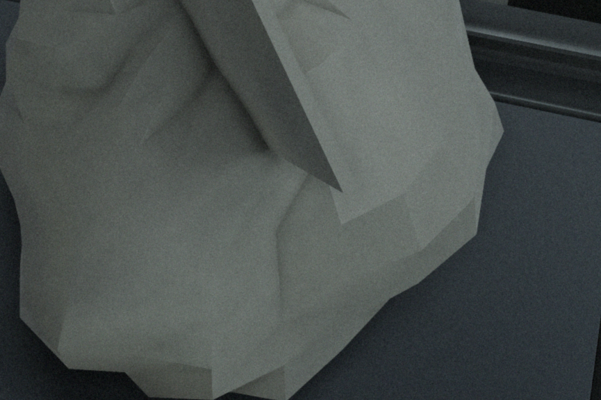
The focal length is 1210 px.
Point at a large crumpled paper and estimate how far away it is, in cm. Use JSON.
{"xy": [164, 107], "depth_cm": 20.8}
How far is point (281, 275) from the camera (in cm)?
20.9
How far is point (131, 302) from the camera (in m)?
0.205
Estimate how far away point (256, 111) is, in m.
0.192
